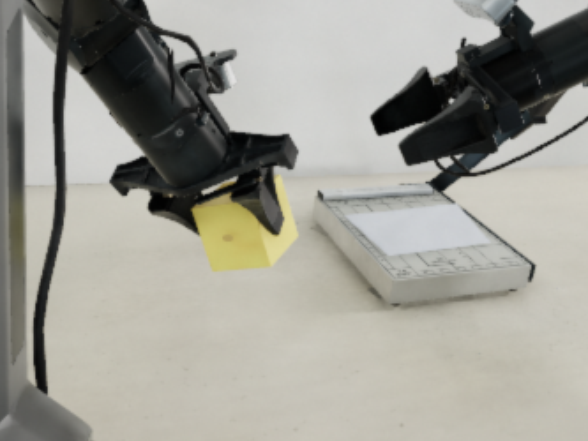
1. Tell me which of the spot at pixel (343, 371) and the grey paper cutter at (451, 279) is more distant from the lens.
The grey paper cutter at (451, 279).
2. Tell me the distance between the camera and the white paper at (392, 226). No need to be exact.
Around 89 cm.
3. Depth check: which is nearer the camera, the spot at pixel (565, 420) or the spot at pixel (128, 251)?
The spot at pixel (565, 420).
